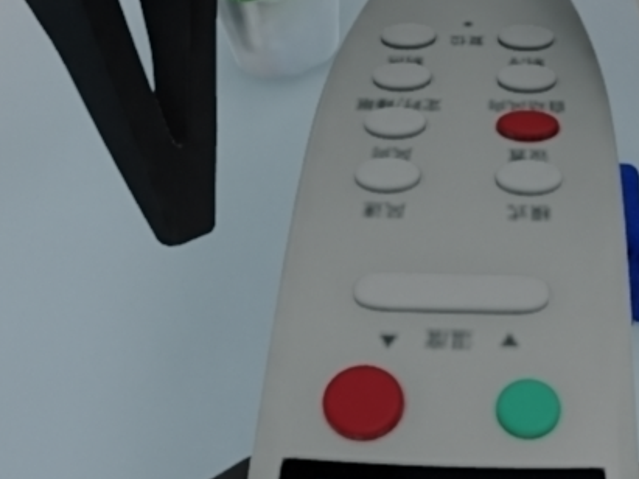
[INFO] depth of point column 282, row 31: 549 millimeters
[INFO] true distance point column 476, row 423 to point column 285, row 282: 27 millimeters
[INFO] distance to point column 350, row 81 minus distance to point column 476, row 423: 34 millimeters
